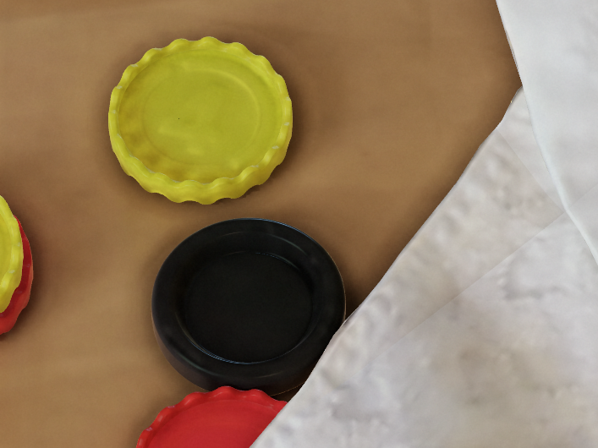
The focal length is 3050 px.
Measured across, the yellow disc near (x=168, y=111) comes to 3.1 centimetres.
Between the black disc near (x=266, y=302) and the yellow disc near (x=168, y=111), the distance is 4.2 centimetres.
